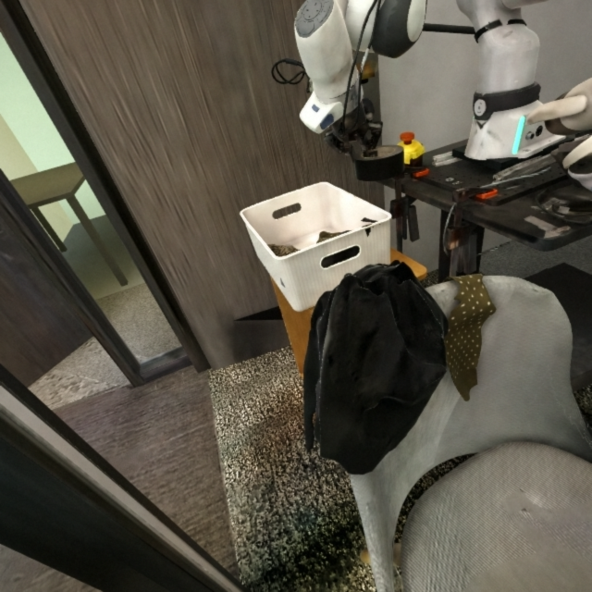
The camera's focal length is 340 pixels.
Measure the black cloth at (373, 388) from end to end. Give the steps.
True size ≈ 30.0 cm
Opposite edges: (370, 471), (380, 263)
Size in pixels = sqrt((380 - 370)^2 + (471 - 263)^2) = 208 px
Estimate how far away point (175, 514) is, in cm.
115.4
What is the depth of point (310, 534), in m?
1.028
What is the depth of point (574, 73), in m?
1.546
